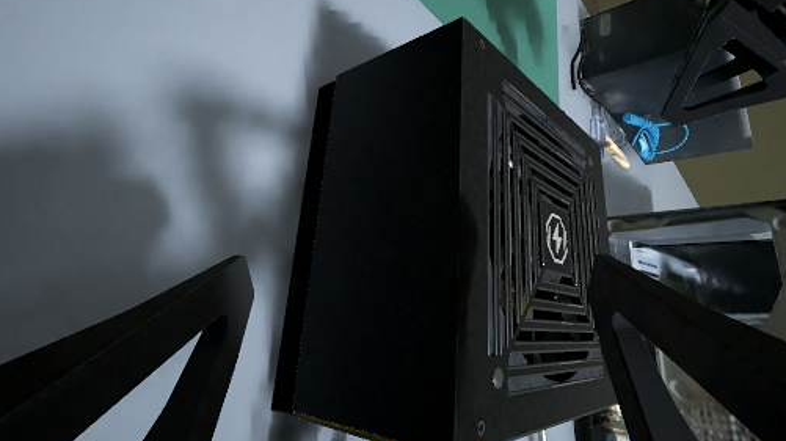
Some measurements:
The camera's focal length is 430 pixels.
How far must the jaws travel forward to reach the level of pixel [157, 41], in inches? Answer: 3 inches.
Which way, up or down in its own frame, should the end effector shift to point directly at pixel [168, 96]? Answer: Shift up.
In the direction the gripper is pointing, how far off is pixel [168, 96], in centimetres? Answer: Approx. 6 centimetres.
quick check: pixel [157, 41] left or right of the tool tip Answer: Left, judging by the image.
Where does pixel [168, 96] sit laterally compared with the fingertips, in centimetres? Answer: Should be 9 centimetres left.
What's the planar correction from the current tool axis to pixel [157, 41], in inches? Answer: Shift 4 inches left and 2 inches up.
